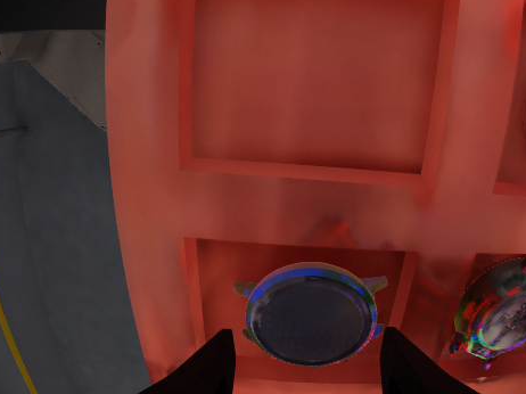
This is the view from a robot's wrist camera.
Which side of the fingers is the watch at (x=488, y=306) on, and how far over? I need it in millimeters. 62 mm to the right
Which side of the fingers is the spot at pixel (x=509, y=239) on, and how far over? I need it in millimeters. 62 mm to the right
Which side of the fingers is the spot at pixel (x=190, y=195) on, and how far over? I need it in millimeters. 31 mm to the left
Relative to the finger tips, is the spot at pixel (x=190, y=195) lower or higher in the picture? higher
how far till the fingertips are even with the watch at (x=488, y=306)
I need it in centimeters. 0.9 cm
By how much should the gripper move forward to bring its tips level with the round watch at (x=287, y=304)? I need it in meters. 0.007 m
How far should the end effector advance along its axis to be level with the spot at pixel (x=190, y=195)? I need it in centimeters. 0.7 cm
